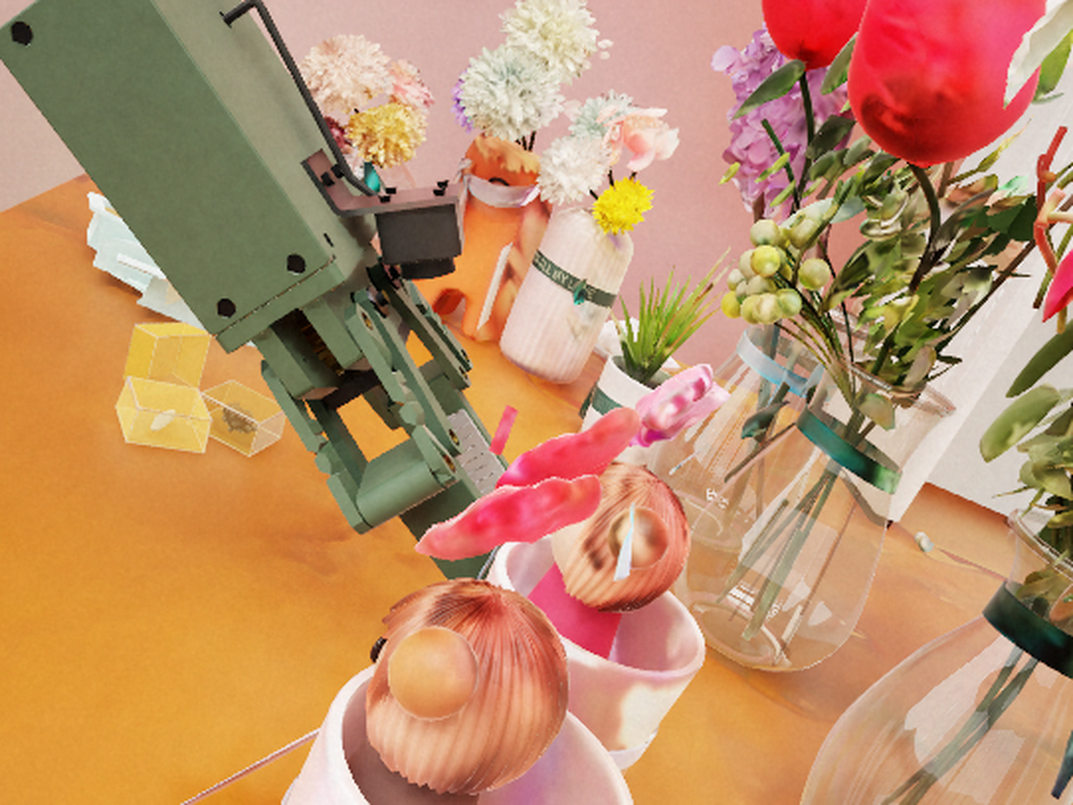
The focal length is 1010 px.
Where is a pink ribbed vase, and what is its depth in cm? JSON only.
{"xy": [565, 275], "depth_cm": 66.6}
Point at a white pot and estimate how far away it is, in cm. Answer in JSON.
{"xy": [630, 370], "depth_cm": 61.5}
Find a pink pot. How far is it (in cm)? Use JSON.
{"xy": [466, 681], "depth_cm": 16.7}
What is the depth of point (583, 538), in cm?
25.5
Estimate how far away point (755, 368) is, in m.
0.528
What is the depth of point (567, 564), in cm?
25.8
